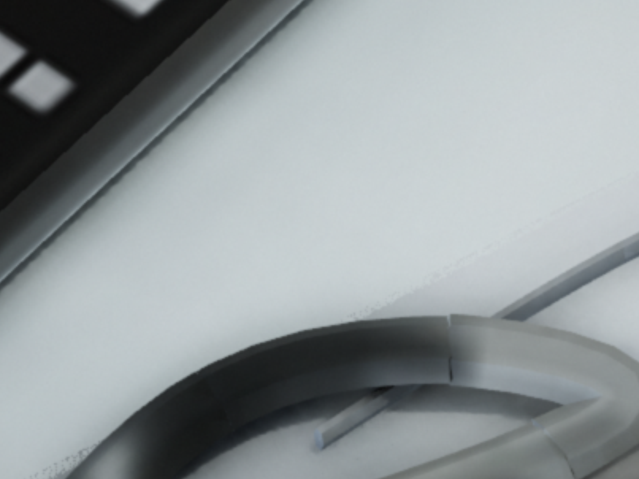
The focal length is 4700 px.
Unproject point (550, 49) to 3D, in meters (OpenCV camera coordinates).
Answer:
(0.030, -0.025, 0.619)

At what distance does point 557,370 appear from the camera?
0.580 m

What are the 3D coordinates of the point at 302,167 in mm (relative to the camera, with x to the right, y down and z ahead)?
(-2, -9, 608)

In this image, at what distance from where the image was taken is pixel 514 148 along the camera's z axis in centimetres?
60.9

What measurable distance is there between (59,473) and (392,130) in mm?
67

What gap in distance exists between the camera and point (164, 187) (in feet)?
1.991

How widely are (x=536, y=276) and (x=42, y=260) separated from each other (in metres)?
0.063

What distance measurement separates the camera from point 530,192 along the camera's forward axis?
60.5cm

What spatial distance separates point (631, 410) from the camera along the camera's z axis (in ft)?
1.896

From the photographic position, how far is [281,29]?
0.622 meters

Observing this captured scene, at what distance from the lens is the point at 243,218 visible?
604mm

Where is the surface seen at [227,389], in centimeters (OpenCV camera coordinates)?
(-1.1, 1.8, 57.8)

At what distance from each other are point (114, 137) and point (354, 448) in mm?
51

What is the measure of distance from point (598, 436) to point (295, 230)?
2.06 inches

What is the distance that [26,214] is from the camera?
0.589 metres

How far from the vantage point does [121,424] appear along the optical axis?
1.920 feet

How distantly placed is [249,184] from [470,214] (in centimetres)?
2.9
